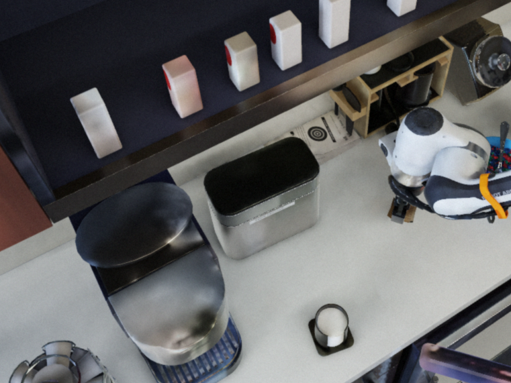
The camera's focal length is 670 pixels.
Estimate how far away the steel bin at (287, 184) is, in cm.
143.8
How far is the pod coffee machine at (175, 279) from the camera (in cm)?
108.9
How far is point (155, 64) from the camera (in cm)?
103.1
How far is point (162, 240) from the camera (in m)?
1.173
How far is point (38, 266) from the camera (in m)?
1.505
